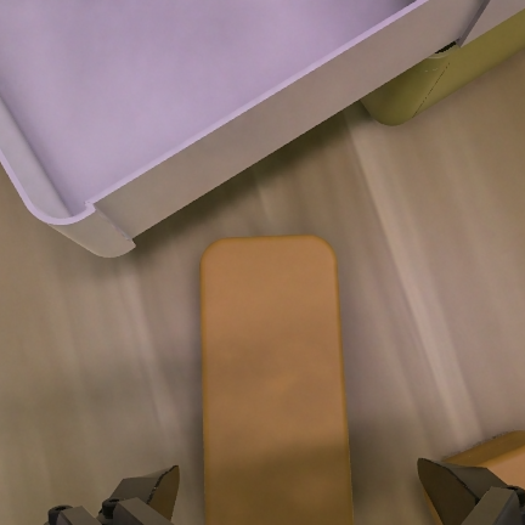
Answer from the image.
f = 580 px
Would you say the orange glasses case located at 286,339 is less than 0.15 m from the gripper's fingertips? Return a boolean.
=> True
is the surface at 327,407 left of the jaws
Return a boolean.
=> False
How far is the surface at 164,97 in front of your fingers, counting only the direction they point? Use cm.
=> Approximately 1.9 cm
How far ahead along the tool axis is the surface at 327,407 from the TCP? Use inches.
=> Approximately 1.7 in
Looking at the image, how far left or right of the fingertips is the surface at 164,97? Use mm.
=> Left: 55 mm
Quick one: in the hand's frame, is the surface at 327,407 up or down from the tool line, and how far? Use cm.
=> Up: 1.3 cm
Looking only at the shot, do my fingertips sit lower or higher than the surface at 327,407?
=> Lower
